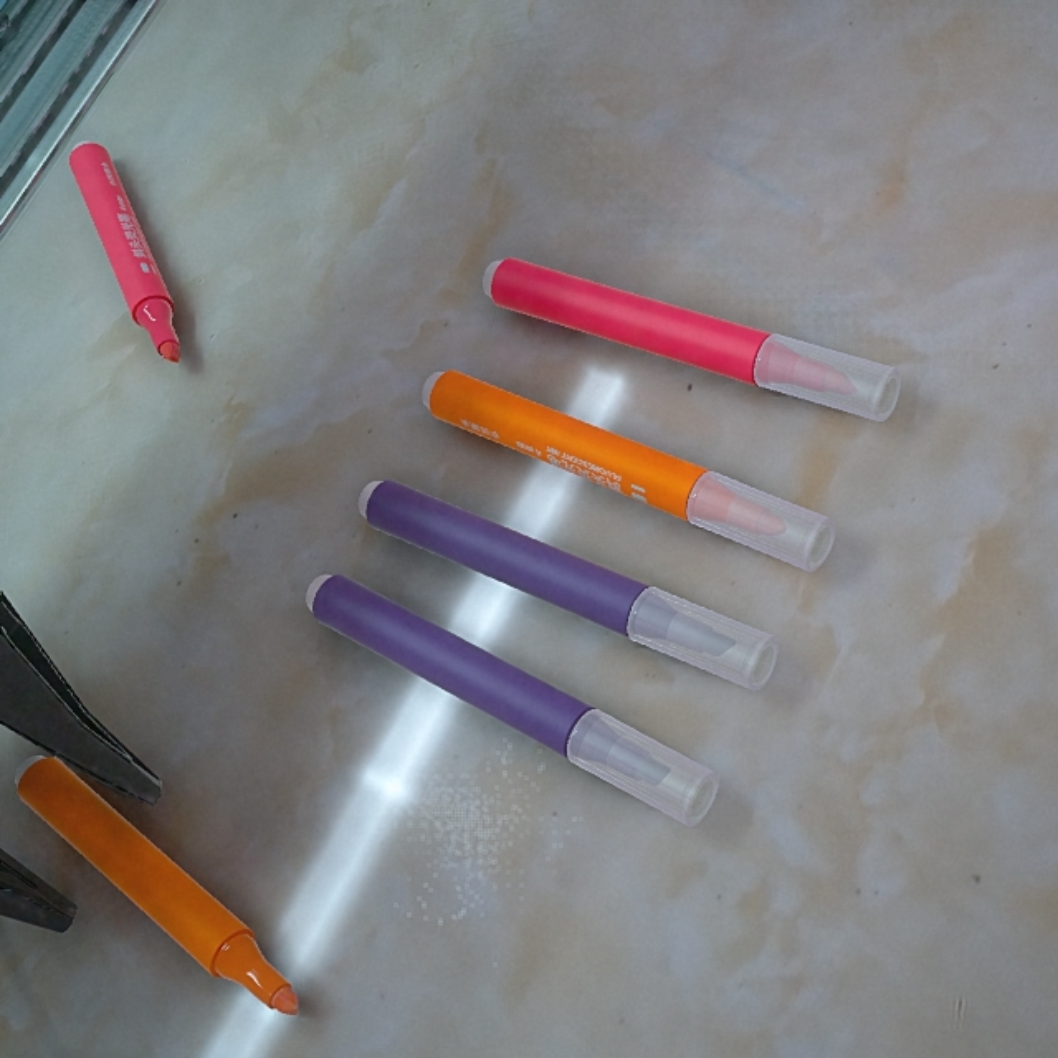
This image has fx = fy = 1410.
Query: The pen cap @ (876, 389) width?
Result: 15 millimetres
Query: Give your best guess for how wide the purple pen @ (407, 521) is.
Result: 14 millimetres
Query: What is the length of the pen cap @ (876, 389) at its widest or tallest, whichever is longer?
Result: 39 millimetres
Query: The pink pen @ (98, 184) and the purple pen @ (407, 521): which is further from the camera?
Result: the pink pen
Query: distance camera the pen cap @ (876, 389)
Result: 366 millimetres
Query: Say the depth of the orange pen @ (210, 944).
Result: 369 millimetres
